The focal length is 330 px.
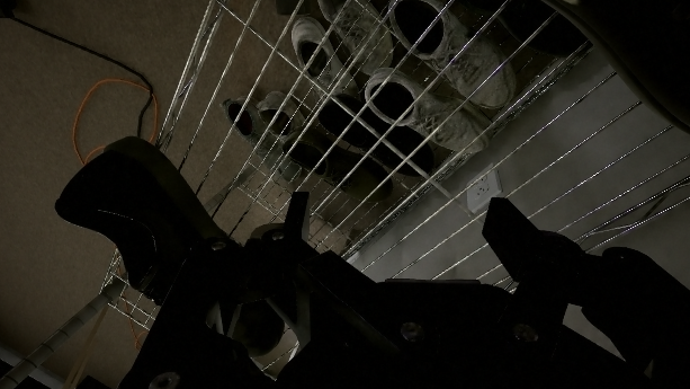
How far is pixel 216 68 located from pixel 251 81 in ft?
0.359

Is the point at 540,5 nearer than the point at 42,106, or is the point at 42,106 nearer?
the point at 540,5

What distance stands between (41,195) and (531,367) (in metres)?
2.018

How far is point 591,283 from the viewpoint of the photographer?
11.1 cm

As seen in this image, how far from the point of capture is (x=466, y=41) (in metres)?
0.554

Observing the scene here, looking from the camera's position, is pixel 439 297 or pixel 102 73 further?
pixel 102 73

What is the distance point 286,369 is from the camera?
0.071 m

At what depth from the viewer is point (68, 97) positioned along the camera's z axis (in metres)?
1.166

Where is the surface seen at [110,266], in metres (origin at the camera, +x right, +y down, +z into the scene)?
(-0.375, 0.116, 0.536)

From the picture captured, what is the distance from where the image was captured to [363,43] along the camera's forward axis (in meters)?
0.744

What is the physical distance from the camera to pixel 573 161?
458 millimetres

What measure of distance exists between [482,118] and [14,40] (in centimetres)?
146.6

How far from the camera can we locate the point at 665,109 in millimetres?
205

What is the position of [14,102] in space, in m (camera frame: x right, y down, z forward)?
(-1.226, -0.342, 1.250)

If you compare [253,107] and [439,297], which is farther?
[253,107]

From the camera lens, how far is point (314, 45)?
2.674ft

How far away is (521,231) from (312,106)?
2.821 ft
